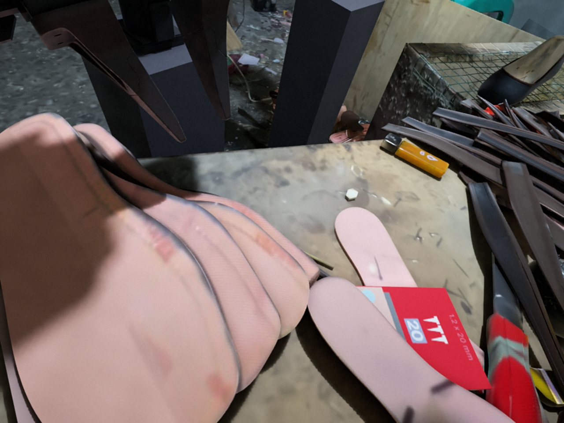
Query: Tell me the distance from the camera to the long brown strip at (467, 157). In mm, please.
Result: Around 332 mm.
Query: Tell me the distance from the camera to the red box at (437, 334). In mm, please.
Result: Around 202 mm.
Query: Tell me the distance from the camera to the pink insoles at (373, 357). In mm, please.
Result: Around 183 mm.
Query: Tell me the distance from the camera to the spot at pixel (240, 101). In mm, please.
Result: Around 1201 mm.
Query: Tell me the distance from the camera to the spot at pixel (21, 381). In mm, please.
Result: Around 142 mm.
